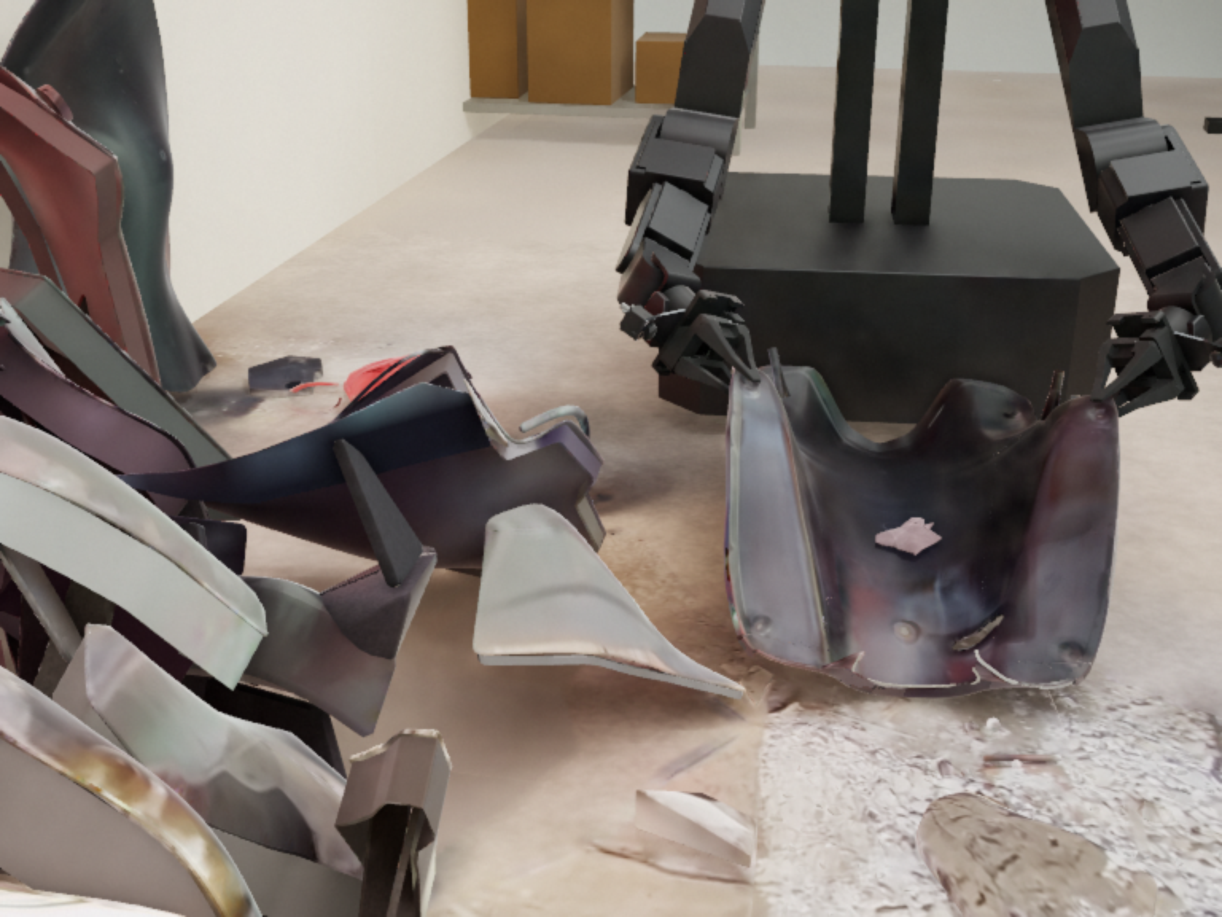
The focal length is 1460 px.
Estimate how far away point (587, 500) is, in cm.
144.3
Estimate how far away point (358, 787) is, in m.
0.964
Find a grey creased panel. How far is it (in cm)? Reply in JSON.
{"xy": [552, 562], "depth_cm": 128.3}
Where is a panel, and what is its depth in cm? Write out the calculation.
Pixel: (295, 371)
Opposite edges: (248, 376), (323, 376)
Size in pixels = 323 - 248 = 75 px
Real size ≈ 11.0 cm
Depth = focal length * real size / size in pixels = 1460 * 11.0 / 75 = 214.1 cm
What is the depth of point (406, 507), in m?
1.379
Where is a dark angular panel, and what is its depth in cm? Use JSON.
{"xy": [436, 419], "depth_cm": 122.6}
